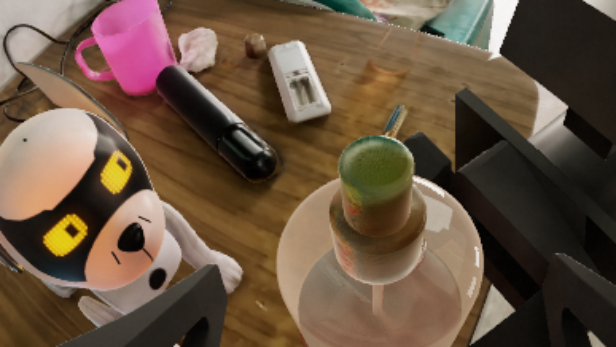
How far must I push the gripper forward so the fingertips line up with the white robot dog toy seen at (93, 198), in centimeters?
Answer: about 5 cm
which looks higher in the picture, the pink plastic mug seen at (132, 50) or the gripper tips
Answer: the pink plastic mug seen at (132, 50)
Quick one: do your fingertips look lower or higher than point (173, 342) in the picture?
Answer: higher
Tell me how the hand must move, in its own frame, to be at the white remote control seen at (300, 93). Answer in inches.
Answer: 3 in to the left, 3 in down, 14 in forward
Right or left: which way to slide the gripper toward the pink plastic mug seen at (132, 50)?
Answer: left
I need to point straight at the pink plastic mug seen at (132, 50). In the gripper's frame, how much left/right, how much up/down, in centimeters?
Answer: 27 cm to the left, 2 cm down
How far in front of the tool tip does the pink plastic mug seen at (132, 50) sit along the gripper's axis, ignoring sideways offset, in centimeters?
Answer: about 33 cm
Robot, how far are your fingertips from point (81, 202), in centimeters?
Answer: about 14 cm
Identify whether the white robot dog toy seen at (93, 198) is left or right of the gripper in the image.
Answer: left
